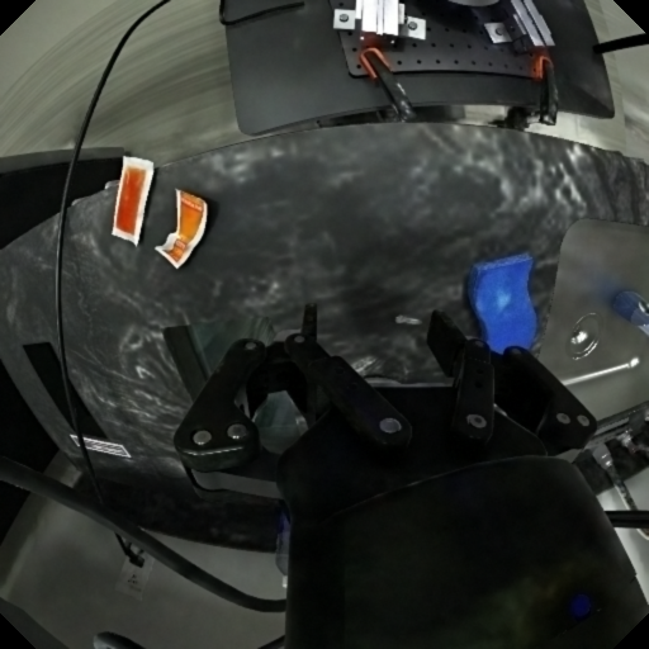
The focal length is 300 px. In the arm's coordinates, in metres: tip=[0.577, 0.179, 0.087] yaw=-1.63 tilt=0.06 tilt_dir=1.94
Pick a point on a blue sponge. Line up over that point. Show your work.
Blue sponge: pixel (512, 321)
Spot straight below the gripper: (359, 258)
Error right in the picture ≈ 0.173 m
Error up in the picture ≈ -0.043 m
Picture right, in the arm's axes = (cos(yaw), sin(yaw)) = (cos(-1.63), sin(-1.63)) = (-0.059, -0.998)
Picture up, in the arm's axes = (-sin(yaw), cos(yaw)) = (0.998, -0.059)
Move = error right × picture right + error up × picture up = 0.173 × (-0.059, -0.998) + (-0.043) × (0.998, -0.059) = (-0.053, -0.170) m
Goal = tip + move = (0.577, 0.179) + (-0.053, -0.170) = (0.524, 0.009) m
Length of the move = √((-0.053)² + (-0.170)²) = 0.178 m
Lined up before the move (within 0.02 m)? 0.178 ≥ 0.02, so no
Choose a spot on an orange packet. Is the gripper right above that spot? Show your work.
Orange packet: pixel (184, 238)
Spot straight below the gripper: (359, 258)
Error right in the picture ≈ -0.173 m
Error up in the picture ≈ 0.017 m
Picture right, in the arm's axes = (cos(yaw), sin(yaw)) = (cos(-1.63), sin(-1.63)) = (-0.059, -0.998)
Picture up, in the arm's axes = (-sin(yaw), cos(yaw)) = (0.998, -0.059)
Move = error right × picture right + error up × picture up = -0.173 × (-0.059, -0.998) + 0.017 × (0.998, -0.059) = (0.027, 0.172) m
Goal = tip + move = (0.577, 0.179) + (0.027, 0.172) = (0.604, 0.351) m
Length of the move = √(0.027² + 0.172²) = 0.174 m
Lined up (within 0.02 m)? 0.174 ≥ 0.02, so no
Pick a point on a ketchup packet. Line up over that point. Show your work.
Ketchup packet: pixel (131, 216)
Spot straight below the gripper: (359, 258)
Error right in the picture ≈ -0.241 m
Error up in the picture ≈ 0.044 m
Picture right, in the arm's axes = (cos(yaw), sin(yaw)) = (cos(-1.63), sin(-1.63)) = (-0.059, -0.998)
Picture up, in the arm's axes = (-sin(yaw), cos(yaw)) = (0.998, -0.059)
Move = error right × picture right + error up × picture up = -0.241 × (-0.059, -0.998) + 0.044 × (0.998, -0.059) = (0.058, 0.238) m
Goal = tip + move = (0.577, 0.179) + (0.058, 0.238) = (0.635, 0.417) m
Length of the move = √(0.058² + 0.238²) = 0.245 m
Lined up before the move (within 0.02 m)? 0.245 ≥ 0.02, so no
